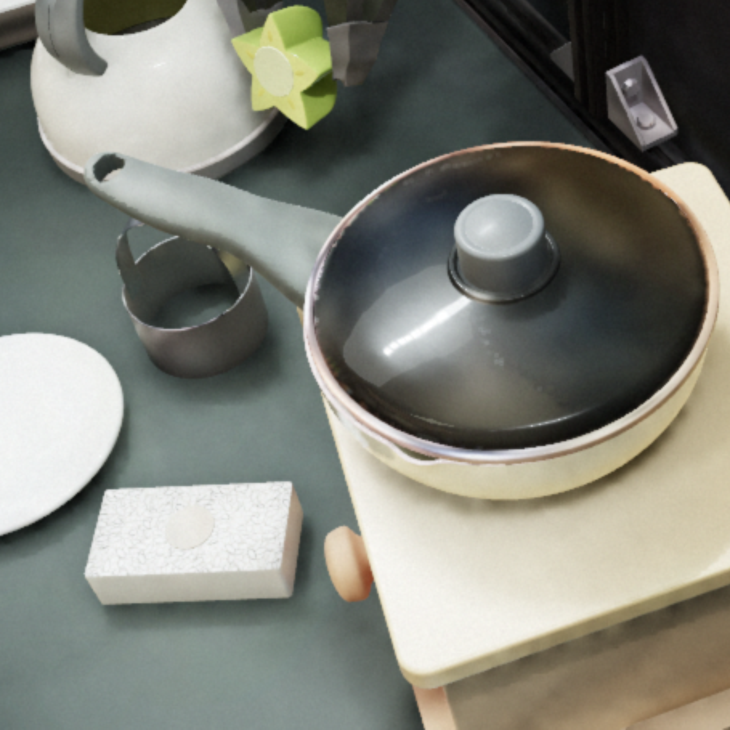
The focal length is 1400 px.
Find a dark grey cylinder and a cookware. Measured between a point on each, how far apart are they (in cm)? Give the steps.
Dark grey cylinder: at (201, 265), depth ≈ 60.9 cm
Cookware: at (512, 336), depth ≈ 38.0 cm
Offset in the image plane ≈ 14.0 cm
Depth offset = 60.9 − 38.0 = 22.9 cm
Total distance = √(offset in the image plane² + depth offset²) = √(14.0² + 22.9²) = 26.8 cm
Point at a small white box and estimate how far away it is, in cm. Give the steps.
Location: (254, 528)
Opposite edges: (91, 547), (299, 539)
Size in the image = √((299 − 91)² + (547 − 539)²) = 208 px
Physical size ≈ 7.4 cm
Distance from the camera = focal length × physical size ÷ size in the image = 1400 × 7.4 ÷ 208 = 49.8 cm
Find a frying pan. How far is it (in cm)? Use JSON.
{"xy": [217, 222], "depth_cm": 43.2}
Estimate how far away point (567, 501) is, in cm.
39.8
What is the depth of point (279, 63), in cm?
58.1
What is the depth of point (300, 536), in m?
0.525
